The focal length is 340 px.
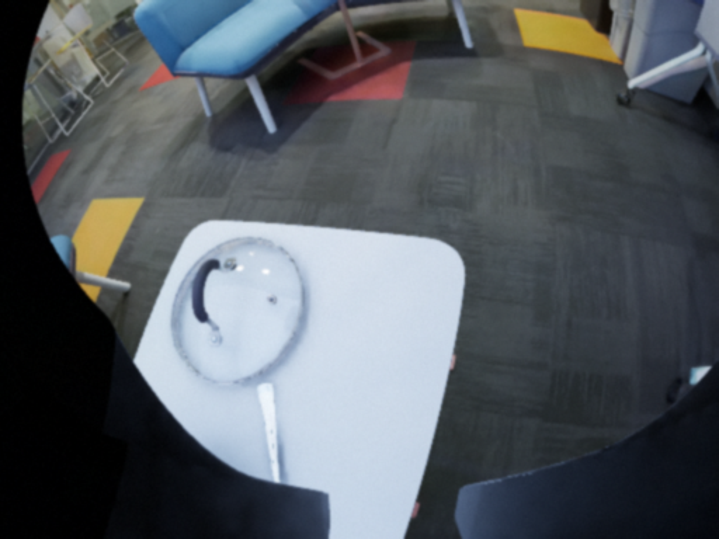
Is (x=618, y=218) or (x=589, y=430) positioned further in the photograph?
(x=618, y=218)

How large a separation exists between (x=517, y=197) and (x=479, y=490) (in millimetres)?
1149

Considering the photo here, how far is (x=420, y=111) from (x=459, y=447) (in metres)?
1.252

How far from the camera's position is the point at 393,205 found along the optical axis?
3.728 feet

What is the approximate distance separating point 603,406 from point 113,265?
198.0 cm

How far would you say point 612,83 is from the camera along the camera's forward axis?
1223 millimetres

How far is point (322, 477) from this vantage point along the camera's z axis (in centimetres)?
26.2

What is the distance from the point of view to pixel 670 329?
737 millimetres

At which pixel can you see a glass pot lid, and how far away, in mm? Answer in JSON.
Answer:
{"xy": [245, 281], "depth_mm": 336}

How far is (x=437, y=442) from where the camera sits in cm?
78.7

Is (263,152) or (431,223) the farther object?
(263,152)

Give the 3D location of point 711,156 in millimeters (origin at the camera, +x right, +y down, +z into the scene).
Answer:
(1647, -529, 930)

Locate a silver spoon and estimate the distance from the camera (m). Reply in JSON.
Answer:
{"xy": [264, 390], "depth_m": 0.305}

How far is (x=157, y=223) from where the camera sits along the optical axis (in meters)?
1.381

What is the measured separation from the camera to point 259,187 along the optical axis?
1318 millimetres

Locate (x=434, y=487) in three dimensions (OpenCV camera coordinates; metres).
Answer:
(0.191, 0.554, 0.735)

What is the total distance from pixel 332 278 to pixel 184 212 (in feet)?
4.219

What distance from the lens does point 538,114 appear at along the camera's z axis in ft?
3.948

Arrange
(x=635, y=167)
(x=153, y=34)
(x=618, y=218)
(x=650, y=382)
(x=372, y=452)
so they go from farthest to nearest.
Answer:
(x=153, y=34), (x=635, y=167), (x=618, y=218), (x=650, y=382), (x=372, y=452)
